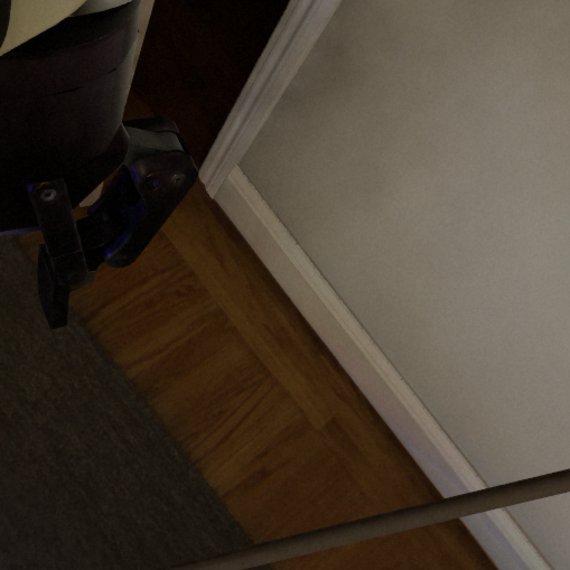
1. What's the distance to the spot at (391, 421) from the camera position? Round it.
4 feet.
2. I want to know how far the spot at (306, 365) is from the camera. Round it.
4 feet.
3. Can you tell me whether the spot at (49, 97) or the spot at (310, 447) is closer to the camera?
The spot at (49, 97).
